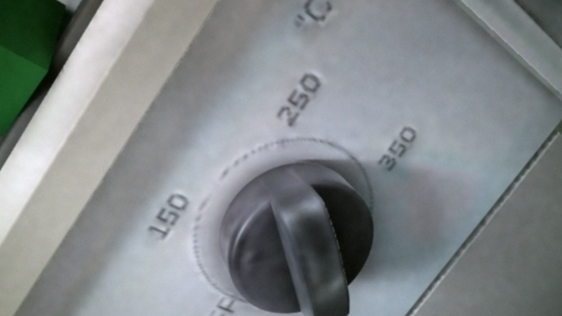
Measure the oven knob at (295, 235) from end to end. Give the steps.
Actual span ≈ 4.1 cm
Edges: (270, 311), (320, 165)
Span in pixels = √((320 - 270)² + (311 - 165)²) = 154 px
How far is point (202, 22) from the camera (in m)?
0.119
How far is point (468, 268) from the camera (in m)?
0.192
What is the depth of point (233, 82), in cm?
13.9
